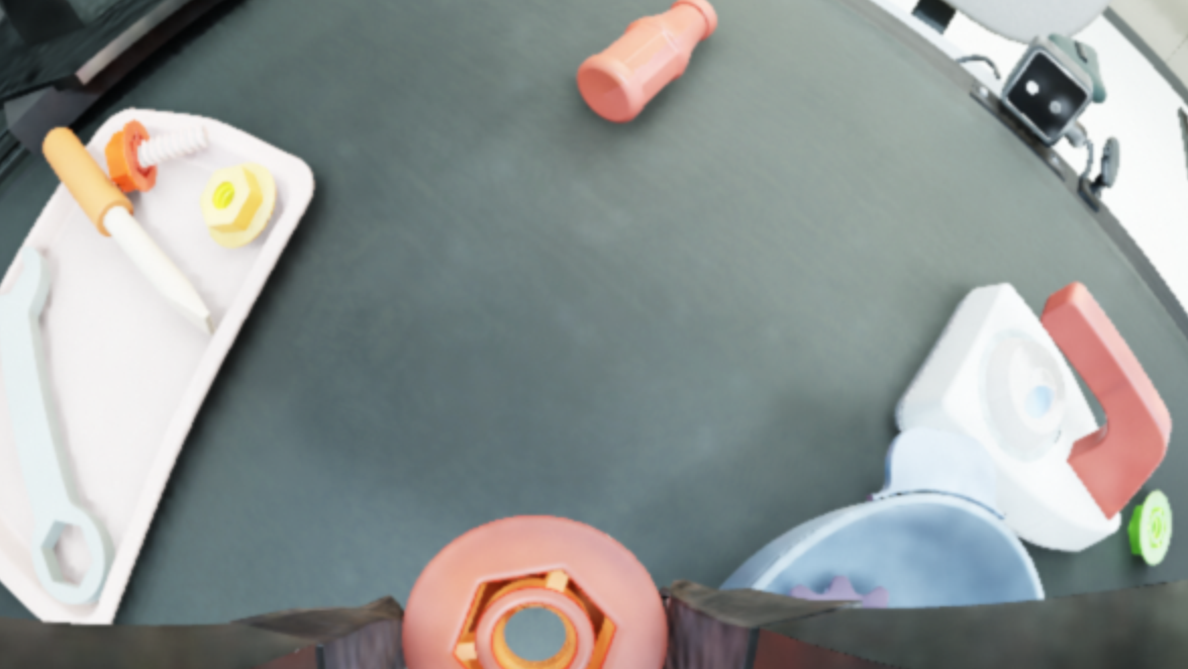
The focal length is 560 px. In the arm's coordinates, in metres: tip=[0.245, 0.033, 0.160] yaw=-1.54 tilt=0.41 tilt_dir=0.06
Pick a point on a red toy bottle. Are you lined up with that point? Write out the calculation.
Red toy bottle: at (657, 43)
Going straight down, the gripper lands at: (538, 566)
Gap right in the picture ≈ 0.050 m
Gap up in the picture ≈ 0.188 m
Picture right, in the arm's axes = (cos(yaw), sin(yaw)) = (cos(-1.54), sin(-1.54)) = (0.031, -1.000)
Picture up, in the arm's axes = (-sin(yaw), cos(yaw)) = (1.000, 0.031)
Move = gap right × picture right + gap up × picture up = 0.050 × (0.031, -1.000) + 0.188 × (1.000, 0.031) = (0.190, -0.044) m
Goal = tip + move = (0.245, 0.033) + (0.190, -0.044) = (0.435, -0.011) m
Length of the move = √(0.190² + (-0.044)²) = 0.195 m
Lined up (within 0.02 m)? 0.195 ≥ 0.02, so no
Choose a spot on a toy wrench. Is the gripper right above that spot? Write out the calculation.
Toy wrench: at (27, 393)
Going straight down, the gripper lands at: (538, 566)
Gap right in the picture ≈ -0.209 m
Gap up in the picture ≈ 0.039 m
Picture right, in the arm's axes = (cos(yaw), sin(yaw)) = (cos(-1.54), sin(-1.54)) = (0.031, -1.000)
Picture up, in the arm's axes = (-sin(yaw), cos(yaw)) = (1.000, 0.031)
Move = gap right × picture right + gap up × picture up = -0.209 × (0.031, -1.000) + 0.039 × (1.000, 0.031) = (0.033, 0.210) m
Goal = tip + move = (0.245, 0.033) + (0.033, 0.210) = (0.278, 0.243) m
Length of the move = √(0.033² + 0.210²) = 0.213 m
Lined up (within 0.02 m)? 0.213 ≥ 0.02, so no
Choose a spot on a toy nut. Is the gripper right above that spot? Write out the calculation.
Toy nut: at (237, 201)
Going straight down, the gripper lands at: (538, 566)
Gap right in the picture ≈ -0.112 m
Gap up in the picture ≈ 0.121 m
Picture right, in the arm's axes = (cos(yaw), sin(yaw)) = (cos(-1.54), sin(-1.54)) = (0.031, -1.000)
Picture up, in the arm's axes = (-sin(yaw), cos(yaw)) = (1.000, 0.031)
Move = gap right × picture right + gap up × picture up = -0.112 × (0.031, -1.000) + 0.121 × (1.000, 0.031) = (0.118, 0.116) m
Goal = tip + move = (0.245, 0.033) + (0.118, 0.116) = (0.363, 0.149) m
Length of the move = √(0.118² + 0.116²) = 0.165 m
Lined up (within 0.02 m)? 0.165 ≥ 0.02, so no
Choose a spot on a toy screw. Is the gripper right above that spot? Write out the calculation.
Toy screw: at (132, 152)
Going straight down, the gripper lands at: (538, 566)
Gap right in the picture ≈ -0.174 m
Gap up in the picture ≈ 0.145 m
Picture right, in the arm's axes = (cos(yaw), sin(yaw)) = (cos(-1.54), sin(-1.54)) = (0.031, -1.000)
Picture up, in the arm's axes = (-sin(yaw), cos(yaw)) = (1.000, 0.031)
Move = gap right × picture right + gap up × picture up = -0.174 × (0.031, -1.000) + 0.145 × (1.000, 0.031) = (0.140, 0.178) m
Goal = tip + move = (0.245, 0.033) + (0.140, 0.178) = (0.385, 0.211) m
Length of the move = √(0.140² + 0.178²) = 0.226 m
Lined up (within 0.02 m)? 0.226 ≥ 0.02, so no
